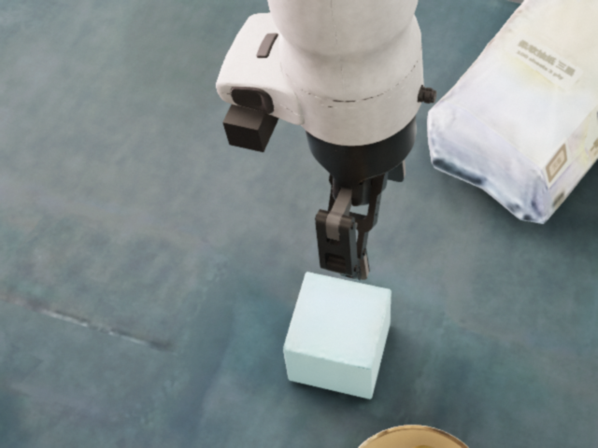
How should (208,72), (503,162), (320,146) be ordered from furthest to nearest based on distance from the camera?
(208,72) > (503,162) > (320,146)

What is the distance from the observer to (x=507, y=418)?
36.31 inches

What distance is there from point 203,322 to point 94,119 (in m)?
0.243

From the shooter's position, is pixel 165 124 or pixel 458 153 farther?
pixel 165 124

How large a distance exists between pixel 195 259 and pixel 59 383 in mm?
159

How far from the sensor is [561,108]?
965 mm

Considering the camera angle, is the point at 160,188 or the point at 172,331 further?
the point at 160,188

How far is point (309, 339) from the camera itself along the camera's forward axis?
893 millimetres

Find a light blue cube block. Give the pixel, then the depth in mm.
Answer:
(335,350), 887 mm

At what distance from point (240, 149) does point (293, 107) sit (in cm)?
35.5

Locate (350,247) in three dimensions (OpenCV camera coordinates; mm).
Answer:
(35, 16, 775)

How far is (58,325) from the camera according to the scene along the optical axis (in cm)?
98.6

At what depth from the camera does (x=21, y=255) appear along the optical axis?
1021 mm

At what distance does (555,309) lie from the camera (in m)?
0.966

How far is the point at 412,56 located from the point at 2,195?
51.0 centimetres

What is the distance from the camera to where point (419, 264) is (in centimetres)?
99.4

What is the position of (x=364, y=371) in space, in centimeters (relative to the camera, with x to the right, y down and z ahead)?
(5.1, 11.4, 88.3)

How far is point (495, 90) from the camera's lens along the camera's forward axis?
3.208 feet
